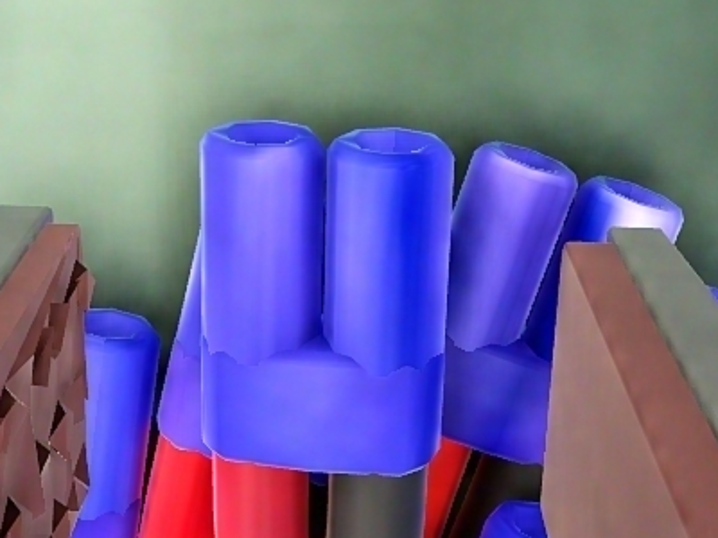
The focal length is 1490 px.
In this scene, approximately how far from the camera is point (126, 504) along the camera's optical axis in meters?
0.126

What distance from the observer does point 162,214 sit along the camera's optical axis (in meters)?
0.126

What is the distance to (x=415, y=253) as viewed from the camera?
0.106m

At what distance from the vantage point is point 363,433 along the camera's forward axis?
11.1cm

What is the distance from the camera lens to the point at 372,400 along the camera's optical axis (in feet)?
0.361

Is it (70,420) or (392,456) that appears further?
(392,456)

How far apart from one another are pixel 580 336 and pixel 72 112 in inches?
2.14

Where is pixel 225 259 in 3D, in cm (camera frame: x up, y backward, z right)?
(0.1, -10.8, -1.0)

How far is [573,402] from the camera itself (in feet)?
0.289

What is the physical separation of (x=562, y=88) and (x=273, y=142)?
26 mm

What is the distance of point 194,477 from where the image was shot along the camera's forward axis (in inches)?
4.90

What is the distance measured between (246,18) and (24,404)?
0.169 ft

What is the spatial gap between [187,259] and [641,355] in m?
0.059

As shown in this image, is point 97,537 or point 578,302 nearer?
point 578,302

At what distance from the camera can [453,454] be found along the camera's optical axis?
124mm

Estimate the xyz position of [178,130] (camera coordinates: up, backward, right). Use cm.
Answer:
(1.2, -12.4, -1.5)
